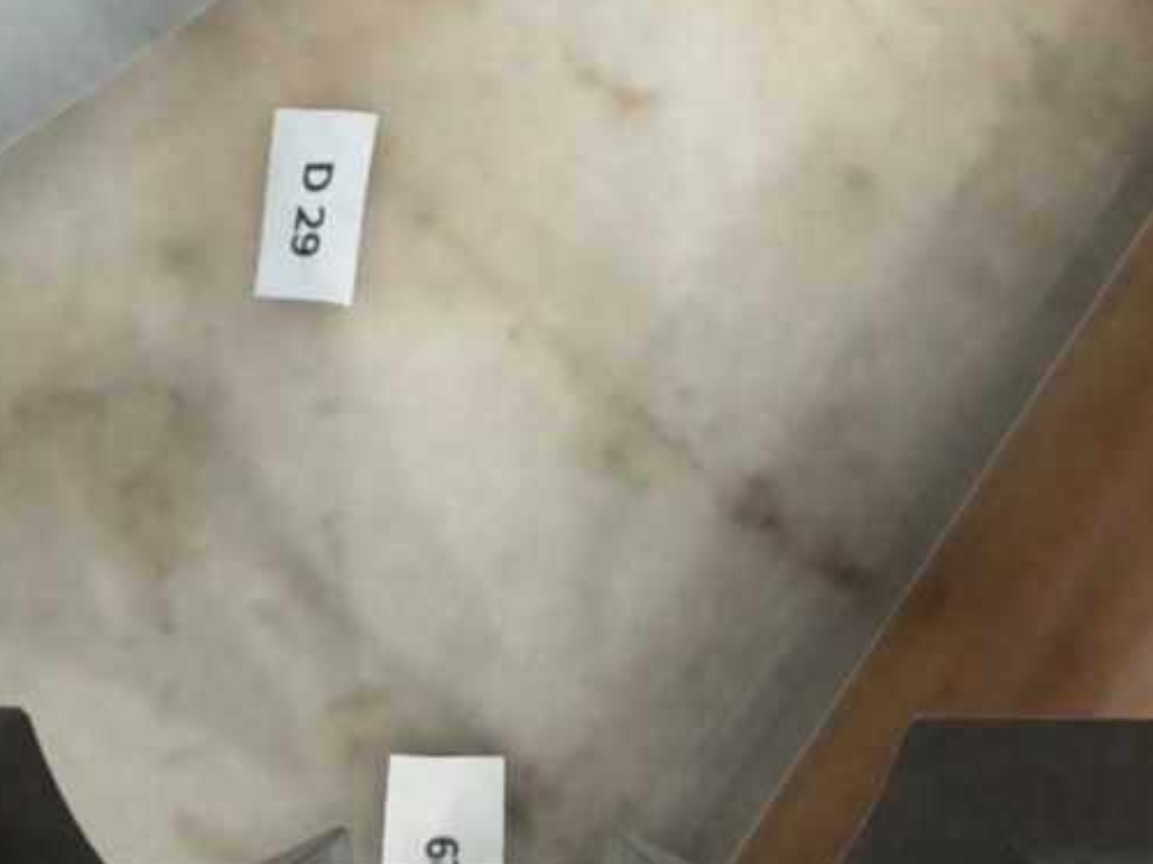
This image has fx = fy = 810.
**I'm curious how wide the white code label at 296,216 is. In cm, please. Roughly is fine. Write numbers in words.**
Two centimetres.

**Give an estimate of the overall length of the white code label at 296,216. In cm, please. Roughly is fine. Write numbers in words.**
Four centimetres.

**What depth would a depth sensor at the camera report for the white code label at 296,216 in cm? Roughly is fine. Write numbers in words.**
Fifteen centimetres.

